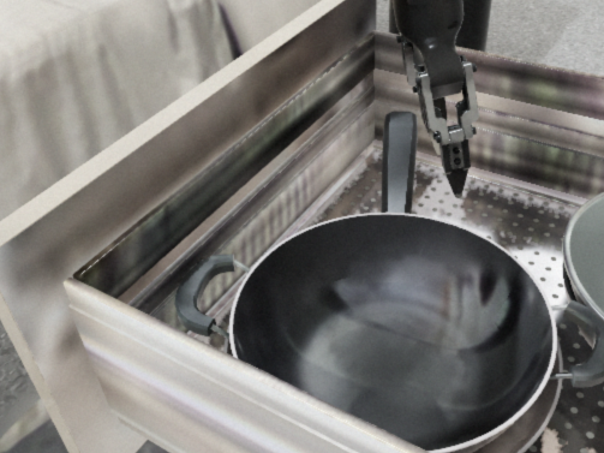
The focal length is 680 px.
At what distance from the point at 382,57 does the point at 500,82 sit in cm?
12.1

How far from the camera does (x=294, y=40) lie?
58.5 centimetres

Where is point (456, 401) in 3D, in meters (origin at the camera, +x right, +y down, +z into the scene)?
(0.112, 0.127, 0.490)

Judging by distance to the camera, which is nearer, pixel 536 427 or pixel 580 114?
pixel 536 427

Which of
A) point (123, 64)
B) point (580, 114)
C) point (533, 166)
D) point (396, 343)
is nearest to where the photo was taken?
point (396, 343)

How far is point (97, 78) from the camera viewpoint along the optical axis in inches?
27.39

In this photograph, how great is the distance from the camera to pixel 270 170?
618 millimetres

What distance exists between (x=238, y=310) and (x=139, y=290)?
7.9 centimetres

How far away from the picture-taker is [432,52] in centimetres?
48.1

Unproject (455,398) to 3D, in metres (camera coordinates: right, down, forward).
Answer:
(0.112, 0.125, 0.492)

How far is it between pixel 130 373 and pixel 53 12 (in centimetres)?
42.4

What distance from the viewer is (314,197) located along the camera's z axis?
2.179ft

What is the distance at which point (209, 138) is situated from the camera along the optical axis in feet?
1.726

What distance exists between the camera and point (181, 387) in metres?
0.409

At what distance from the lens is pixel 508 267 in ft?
1.684

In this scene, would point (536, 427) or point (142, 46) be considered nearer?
point (536, 427)

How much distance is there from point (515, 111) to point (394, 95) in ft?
0.407
